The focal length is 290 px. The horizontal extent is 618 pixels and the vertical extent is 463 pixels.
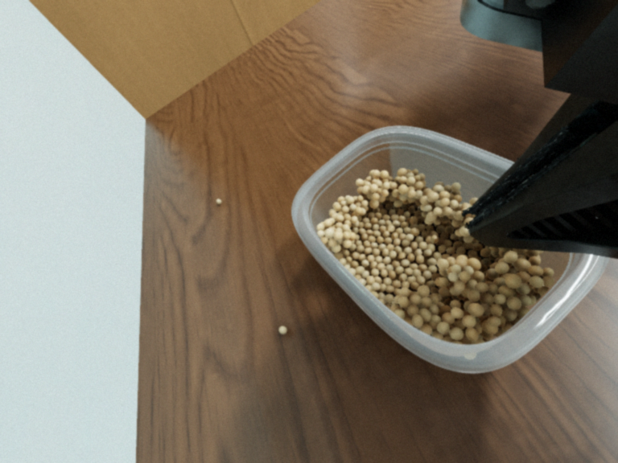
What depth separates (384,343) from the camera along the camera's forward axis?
20.2cm

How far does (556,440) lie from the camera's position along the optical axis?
0.149 m

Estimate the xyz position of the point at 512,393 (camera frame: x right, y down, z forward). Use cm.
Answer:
(11.7, 9.3, 16.5)

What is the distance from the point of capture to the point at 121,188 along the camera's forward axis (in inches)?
15.07

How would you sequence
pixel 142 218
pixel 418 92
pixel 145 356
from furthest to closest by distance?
pixel 142 218 > pixel 418 92 > pixel 145 356

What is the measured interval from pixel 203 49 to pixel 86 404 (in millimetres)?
594

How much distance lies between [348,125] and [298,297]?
218mm

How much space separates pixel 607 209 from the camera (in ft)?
0.328

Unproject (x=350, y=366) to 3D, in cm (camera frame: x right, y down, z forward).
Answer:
(2.9, 9.5, 20.2)

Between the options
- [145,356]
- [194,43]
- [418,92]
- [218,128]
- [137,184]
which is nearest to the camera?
[145,356]

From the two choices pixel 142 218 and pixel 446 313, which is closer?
pixel 446 313

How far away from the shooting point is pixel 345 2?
55.5cm

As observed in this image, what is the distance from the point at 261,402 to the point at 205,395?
1.98 inches

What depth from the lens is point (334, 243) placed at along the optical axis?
208 millimetres

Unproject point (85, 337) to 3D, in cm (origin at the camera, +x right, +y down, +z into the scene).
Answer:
(-18.0, 8.5, 23.2)

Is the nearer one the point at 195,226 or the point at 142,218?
the point at 195,226

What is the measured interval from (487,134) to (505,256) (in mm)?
164

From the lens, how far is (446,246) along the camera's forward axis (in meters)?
0.200

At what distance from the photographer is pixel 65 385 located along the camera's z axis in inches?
7.89

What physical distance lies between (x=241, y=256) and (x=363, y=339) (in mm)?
148

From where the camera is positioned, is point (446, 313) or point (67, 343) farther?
point (67, 343)

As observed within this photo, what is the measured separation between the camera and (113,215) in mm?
340

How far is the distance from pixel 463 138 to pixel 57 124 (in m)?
0.445
